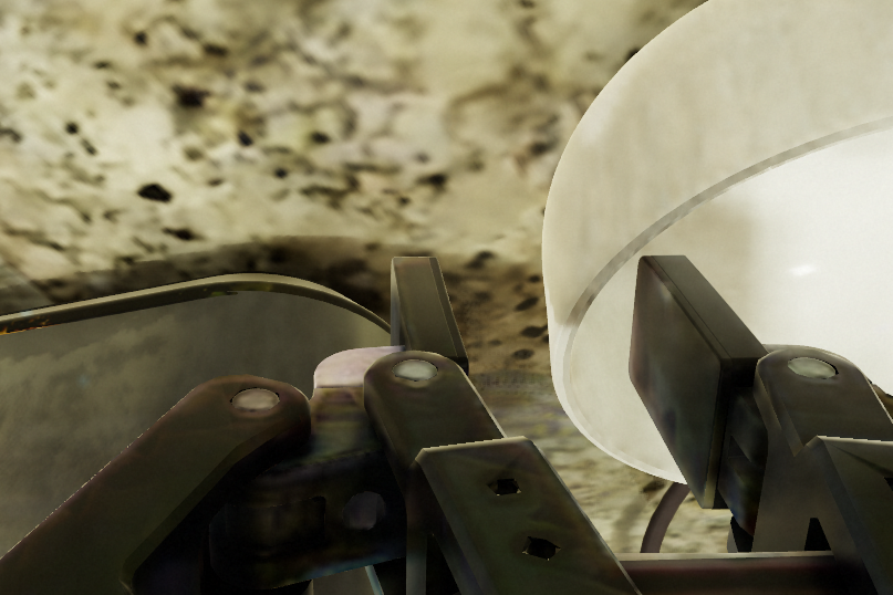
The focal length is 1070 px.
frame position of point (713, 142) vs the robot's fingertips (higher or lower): higher
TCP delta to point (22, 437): left 9.5cm, down 4.6cm, forward 3.9cm
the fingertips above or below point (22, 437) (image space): above
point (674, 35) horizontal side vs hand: right
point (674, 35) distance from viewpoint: 16.8cm
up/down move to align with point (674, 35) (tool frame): up 4.1cm
